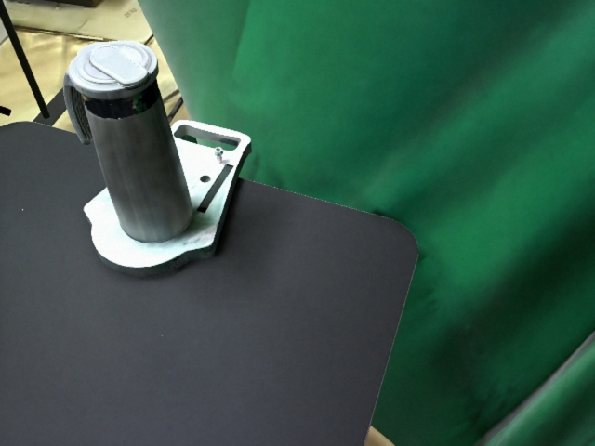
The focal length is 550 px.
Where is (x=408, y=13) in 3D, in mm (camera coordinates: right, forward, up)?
(105, 520, 198)

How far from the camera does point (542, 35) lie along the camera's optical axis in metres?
0.444

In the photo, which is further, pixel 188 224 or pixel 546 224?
pixel 188 224

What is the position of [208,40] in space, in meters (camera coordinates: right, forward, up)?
(-0.146, 0.902, 0.300)

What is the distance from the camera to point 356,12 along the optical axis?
0.570 meters

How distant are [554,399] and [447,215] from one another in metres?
0.234

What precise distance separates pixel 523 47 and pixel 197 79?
0.708 meters

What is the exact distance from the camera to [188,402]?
589 mm

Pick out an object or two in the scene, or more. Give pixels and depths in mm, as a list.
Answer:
- metal mounting plate (202, 182): 773 mm
- gray pitcher (135, 140): 579 mm

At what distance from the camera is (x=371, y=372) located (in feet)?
2.009

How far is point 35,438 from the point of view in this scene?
564mm

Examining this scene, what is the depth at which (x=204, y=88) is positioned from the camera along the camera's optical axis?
1.029 m

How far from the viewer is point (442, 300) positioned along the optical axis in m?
0.779

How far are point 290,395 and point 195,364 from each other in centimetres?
11.3

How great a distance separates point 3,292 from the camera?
2.226ft

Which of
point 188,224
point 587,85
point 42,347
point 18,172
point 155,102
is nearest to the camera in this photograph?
point 587,85

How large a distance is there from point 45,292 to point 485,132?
1.786 feet

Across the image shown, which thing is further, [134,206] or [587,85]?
[134,206]
